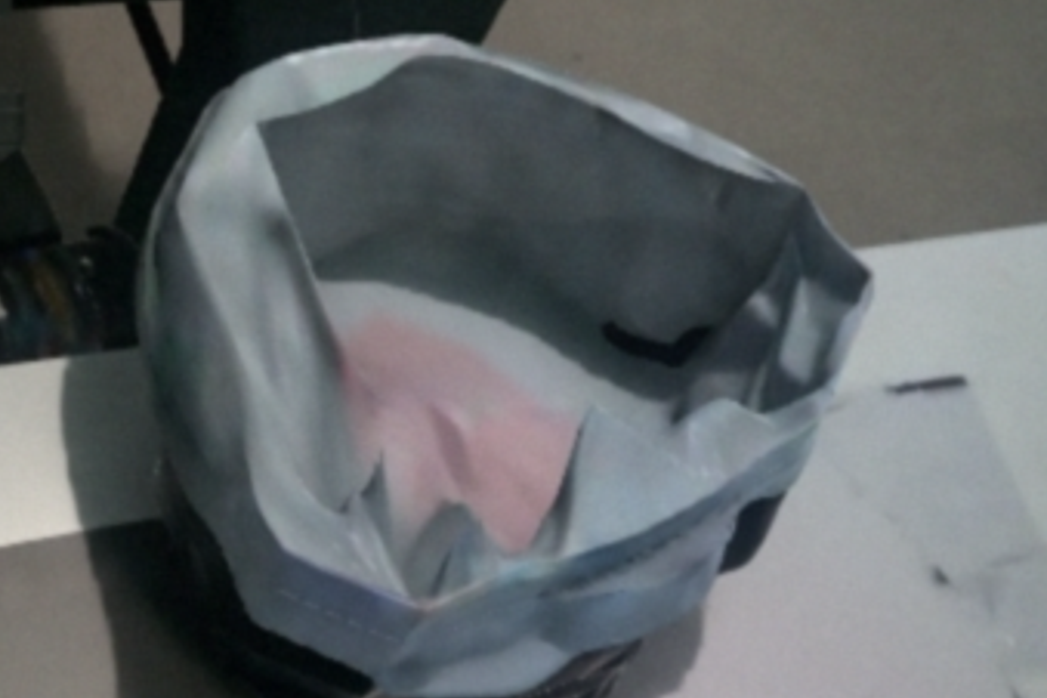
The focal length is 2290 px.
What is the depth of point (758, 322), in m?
0.96
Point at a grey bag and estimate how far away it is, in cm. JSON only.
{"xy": [347, 362], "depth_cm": 92.7}
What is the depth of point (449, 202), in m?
1.02
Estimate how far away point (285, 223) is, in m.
0.89
